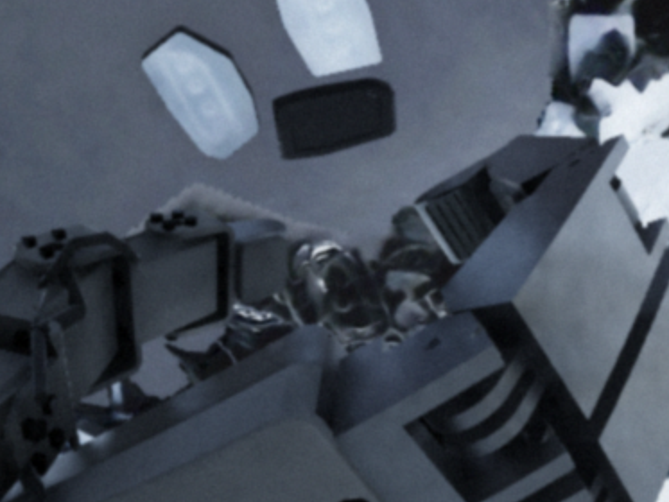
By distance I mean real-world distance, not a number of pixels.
Report the point-to-point distance between the spot at pixel [235, 294] and the spot at pixel [155, 246]. -> The distance is about 3.2 cm.
does the spot at pixel [253, 415] sit closer to the lens than the spot at pixel [235, 294] does -> yep
Which is farther from the spot the photo was taken from, the spot at pixel [264, 339] or the spot at pixel [603, 476]? -> That would be the spot at pixel [264, 339].
Looking at this photo, what's the depth of the spot at pixel [56, 364]? -> Roughly 10.5 cm from the viewpoint.
How much farther off is the spot at pixel [155, 246] than the spot at pixel [417, 404]? -> Just about 8.4 cm.
